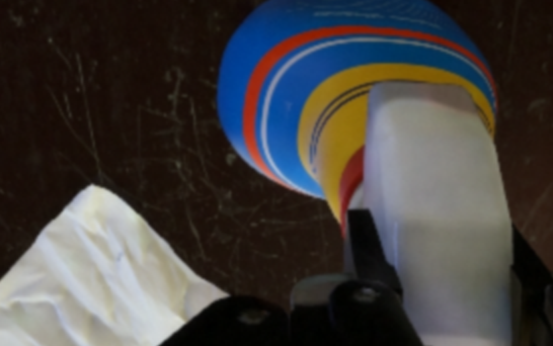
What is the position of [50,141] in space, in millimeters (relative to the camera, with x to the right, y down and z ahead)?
(-131, -19, 441)

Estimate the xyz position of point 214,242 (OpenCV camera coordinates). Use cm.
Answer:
(-3.7, 4.1, 46.2)

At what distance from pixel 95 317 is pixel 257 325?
380mm

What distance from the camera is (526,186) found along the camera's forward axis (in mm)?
451

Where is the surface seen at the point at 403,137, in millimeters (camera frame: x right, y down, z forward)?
(25, -7, 151)

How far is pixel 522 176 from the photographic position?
0.449 meters

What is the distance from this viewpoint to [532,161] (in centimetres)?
44.6

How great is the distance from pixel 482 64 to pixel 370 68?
0.165 ft

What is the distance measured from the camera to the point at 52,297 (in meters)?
0.466

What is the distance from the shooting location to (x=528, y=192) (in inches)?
17.80

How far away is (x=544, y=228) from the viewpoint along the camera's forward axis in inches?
18.08

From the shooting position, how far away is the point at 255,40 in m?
0.285

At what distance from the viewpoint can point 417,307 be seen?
141 millimetres

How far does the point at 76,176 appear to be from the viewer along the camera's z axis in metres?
0.448

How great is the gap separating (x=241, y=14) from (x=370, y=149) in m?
0.268

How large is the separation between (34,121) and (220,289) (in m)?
0.148
